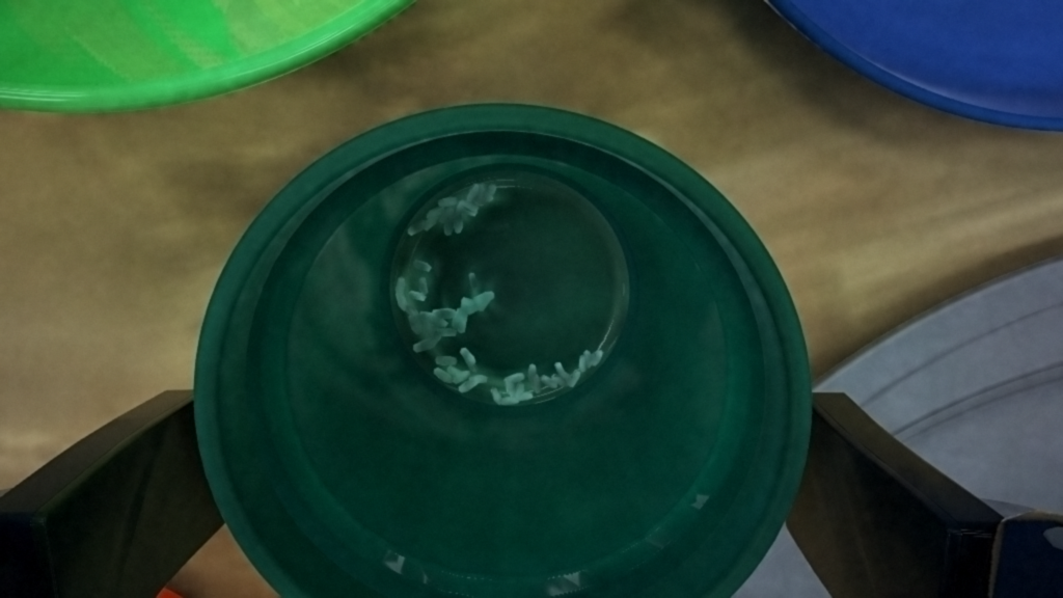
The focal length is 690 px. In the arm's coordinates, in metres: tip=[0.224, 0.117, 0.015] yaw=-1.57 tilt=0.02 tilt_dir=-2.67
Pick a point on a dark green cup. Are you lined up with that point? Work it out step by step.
Dark green cup: pixel (471, 269)
Going straight down, the gripper lands at: (514, 337)
Offset right in the picture ≈ -0.010 m
Offset up in the picture ≈ 0.016 m
Picture right, in the arm's axes = (cos(yaw), sin(yaw)) = (cos(-1.57), sin(-1.57)) = (0.001, -1.000)
Picture up, in the arm's axes = (-sin(yaw), cos(yaw)) = (1.000, 0.001)
Move = offset right · picture right + offset up · picture up = -0.010 · (0.001, -1.000) + 0.016 · (1.000, 0.001) = (0.016, 0.010) m
New position = tip + move = (0.224, 0.117) + (0.016, 0.010) = (0.240, 0.127) m
Distance to move = √(0.016² + 0.010²) = 0.019 m
Lined up (within 0.02 m)? 0.019 < 0.02, so yes
